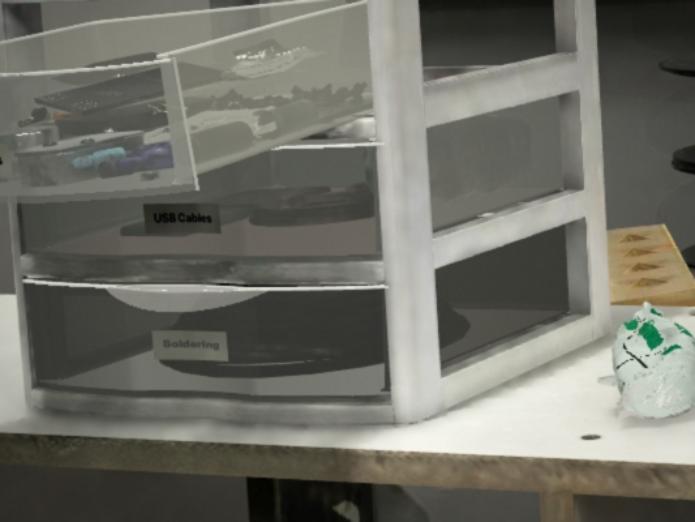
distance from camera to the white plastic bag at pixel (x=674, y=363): 1.00m
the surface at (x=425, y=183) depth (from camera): 1.02m
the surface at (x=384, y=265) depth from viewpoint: 1.01m
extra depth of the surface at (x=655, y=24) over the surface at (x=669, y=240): 0.49m
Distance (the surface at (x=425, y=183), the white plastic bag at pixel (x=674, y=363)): 0.12m
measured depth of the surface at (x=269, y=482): 2.05m
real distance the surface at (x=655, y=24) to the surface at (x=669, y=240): 0.52m
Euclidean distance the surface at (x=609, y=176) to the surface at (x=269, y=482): 0.36m
